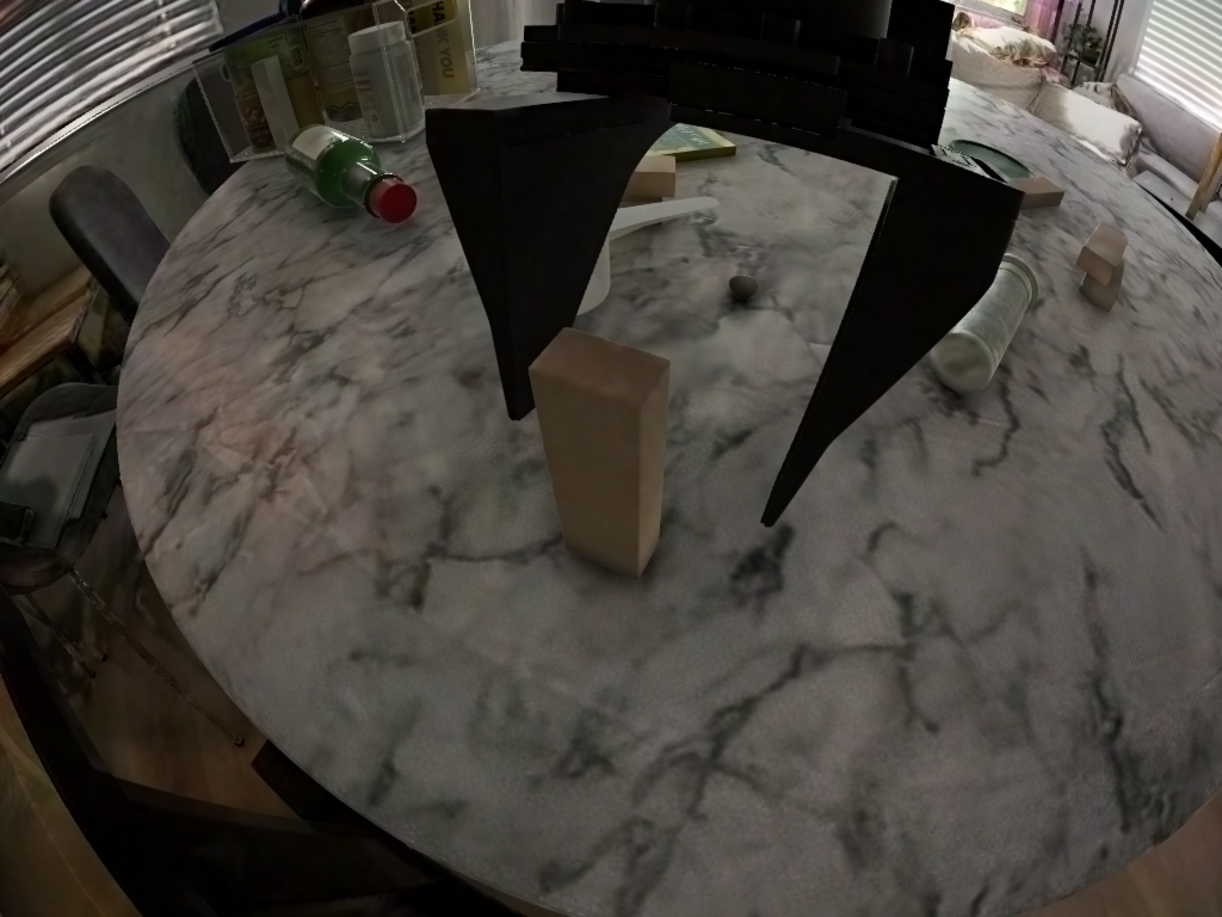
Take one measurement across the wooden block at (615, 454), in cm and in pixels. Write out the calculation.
True span ≈ 2.8 cm
Edges: (544, 450), (664, 457)
Span in the image = sqrt((664 - 544)^2 + (457 - 450)^2) = 120 px
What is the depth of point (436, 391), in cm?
21.4
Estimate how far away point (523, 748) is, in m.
0.134
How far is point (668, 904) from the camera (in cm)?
10.7
